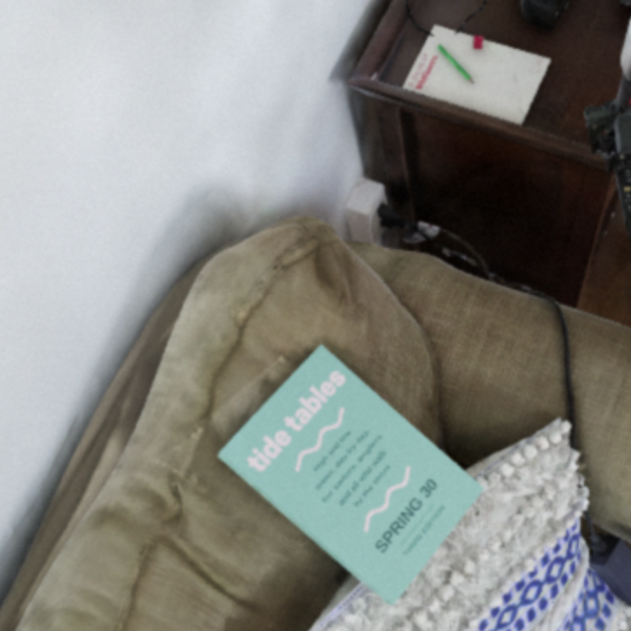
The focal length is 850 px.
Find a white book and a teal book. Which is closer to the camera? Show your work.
White book: at (497, 77), depth ≈ 125.0 cm
Teal book: at (283, 448), depth ≈ 87.6 cm
Comparison: 87.6 < 125.0
Closer to the camera: teal book
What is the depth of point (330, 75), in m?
1.269
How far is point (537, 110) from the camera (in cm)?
123.5
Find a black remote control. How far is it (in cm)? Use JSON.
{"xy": [630, 173], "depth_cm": 104.1}
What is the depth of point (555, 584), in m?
1.029
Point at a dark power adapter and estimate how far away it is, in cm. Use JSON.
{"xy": [621, 577], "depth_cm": 110.6}
